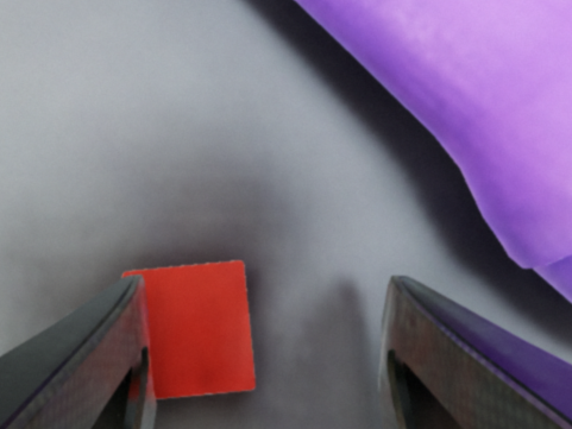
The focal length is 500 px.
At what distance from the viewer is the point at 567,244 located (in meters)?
0.08

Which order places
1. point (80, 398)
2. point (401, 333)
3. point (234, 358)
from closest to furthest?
point (80, 398) < point (401, 333) < point (234, 358)

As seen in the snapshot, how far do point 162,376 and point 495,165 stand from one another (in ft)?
0.23

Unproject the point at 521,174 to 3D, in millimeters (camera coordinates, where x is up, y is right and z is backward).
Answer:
(7, 37, -84)

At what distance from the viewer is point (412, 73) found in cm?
9.3

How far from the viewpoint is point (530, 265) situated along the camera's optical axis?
3.62 inches

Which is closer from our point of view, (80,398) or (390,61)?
(80,398)

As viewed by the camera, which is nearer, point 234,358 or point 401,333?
point 401,333

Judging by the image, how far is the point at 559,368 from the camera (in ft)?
0.17

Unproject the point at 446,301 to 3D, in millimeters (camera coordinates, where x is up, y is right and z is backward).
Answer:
(-12, 22, -75)

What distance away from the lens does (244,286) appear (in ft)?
0.34

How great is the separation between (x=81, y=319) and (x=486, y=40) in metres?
0.07

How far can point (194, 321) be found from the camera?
3.94 inches

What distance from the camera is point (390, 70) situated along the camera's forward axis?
0.10m

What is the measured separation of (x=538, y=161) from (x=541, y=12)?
0.02m

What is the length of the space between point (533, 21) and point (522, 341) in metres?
0.05

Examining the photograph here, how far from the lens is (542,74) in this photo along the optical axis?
81mm

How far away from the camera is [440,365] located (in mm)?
63

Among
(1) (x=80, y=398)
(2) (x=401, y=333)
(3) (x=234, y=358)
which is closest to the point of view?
(1) (x=80, y=398)

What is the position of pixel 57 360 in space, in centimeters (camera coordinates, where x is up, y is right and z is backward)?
(-1.5, -2.3, -4.9)

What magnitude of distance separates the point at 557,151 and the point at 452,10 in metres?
0.03

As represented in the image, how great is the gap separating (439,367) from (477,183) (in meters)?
0.04
